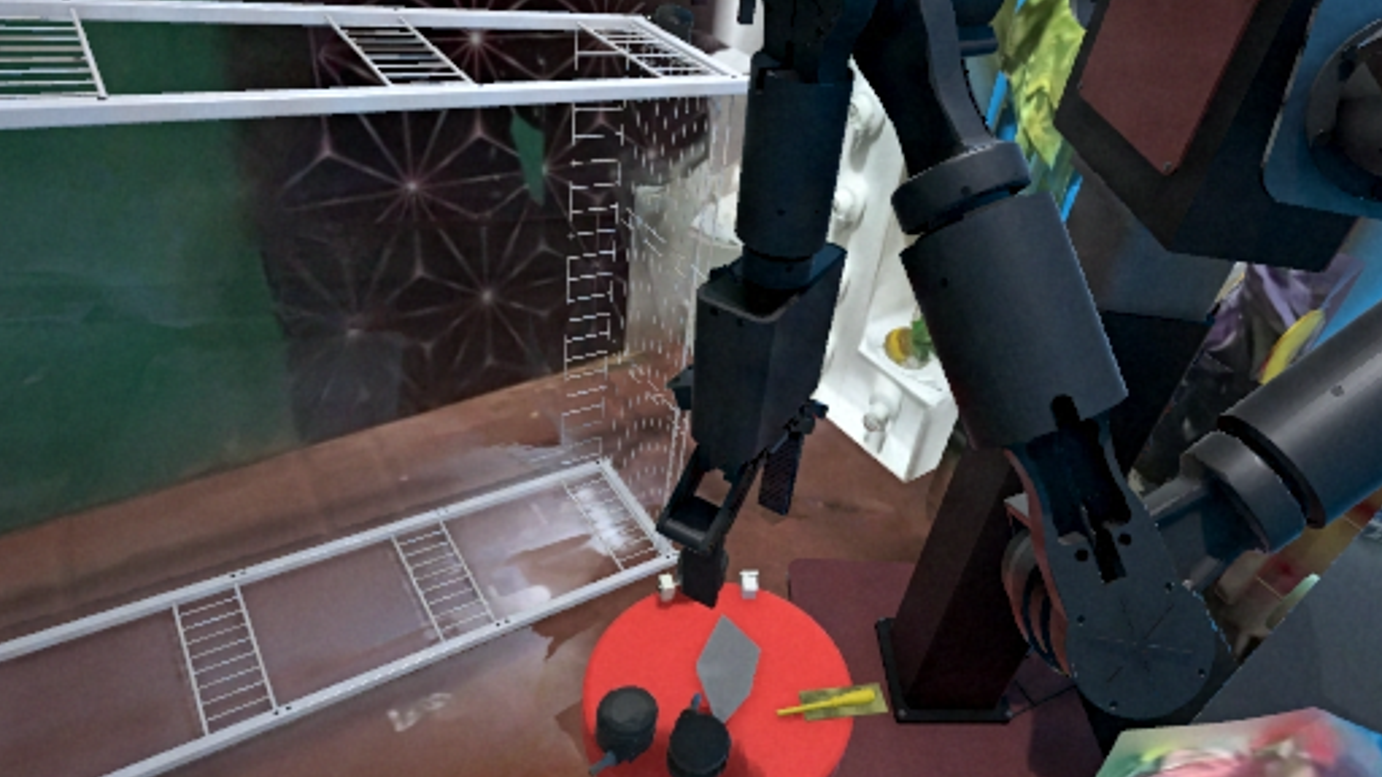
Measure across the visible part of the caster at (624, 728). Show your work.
True size: about 6.3 cm
Opposite edges: (621, 762), (630, 685)
Size in pixels = sqrt((630 - 621)^2 + (762 - 685)^2) = 78 px
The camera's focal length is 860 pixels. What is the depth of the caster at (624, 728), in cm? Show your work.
Distance = focal length * true size / size in pixels = 860 * 6.3 / 78 = 69.5 cm
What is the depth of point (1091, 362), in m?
0.353
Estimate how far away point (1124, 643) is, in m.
0.372
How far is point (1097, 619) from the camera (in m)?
0.373
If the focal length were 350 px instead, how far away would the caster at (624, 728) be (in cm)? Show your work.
Distance = focal length * true size / size in pixels = 350 * 6.3 / 78 = 28.3 cm
